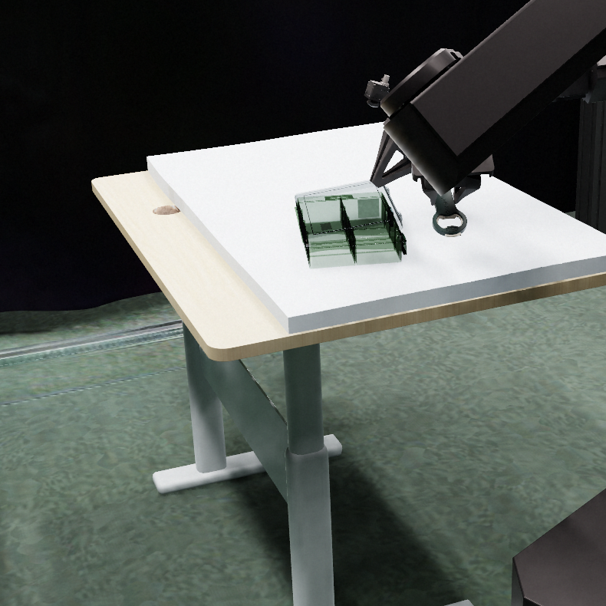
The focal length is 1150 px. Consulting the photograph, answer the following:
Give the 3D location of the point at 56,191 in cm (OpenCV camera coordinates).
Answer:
(-60.1, -27.2, 278.3)

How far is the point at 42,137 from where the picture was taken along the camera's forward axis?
107.25 inches

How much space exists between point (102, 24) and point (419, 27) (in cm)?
85.3

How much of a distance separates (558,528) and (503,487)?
0.547 meters

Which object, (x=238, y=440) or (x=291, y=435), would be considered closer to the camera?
(x=291, y=435)

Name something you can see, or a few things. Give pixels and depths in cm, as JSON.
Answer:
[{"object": "black bottle opener", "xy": [446, 203], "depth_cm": 153.1}, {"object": "clear plastic compartment box", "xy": [343, 216], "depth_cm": 158.2}]

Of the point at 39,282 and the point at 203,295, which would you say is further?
the point at 39,282

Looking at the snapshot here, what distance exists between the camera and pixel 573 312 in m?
2.908

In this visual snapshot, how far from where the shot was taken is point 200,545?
2060 millimetres

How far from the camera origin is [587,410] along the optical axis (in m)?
2.447

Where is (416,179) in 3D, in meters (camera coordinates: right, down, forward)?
(0.142, -0.155, 1.447)

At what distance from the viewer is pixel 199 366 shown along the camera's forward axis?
2146 millimetres

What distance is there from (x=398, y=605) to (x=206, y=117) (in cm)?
146.1

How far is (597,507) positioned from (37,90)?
1658 mm

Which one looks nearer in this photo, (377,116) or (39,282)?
(39,282)

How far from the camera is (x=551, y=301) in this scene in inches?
117.28

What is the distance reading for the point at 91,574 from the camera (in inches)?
78.39

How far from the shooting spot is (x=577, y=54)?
1.062 m
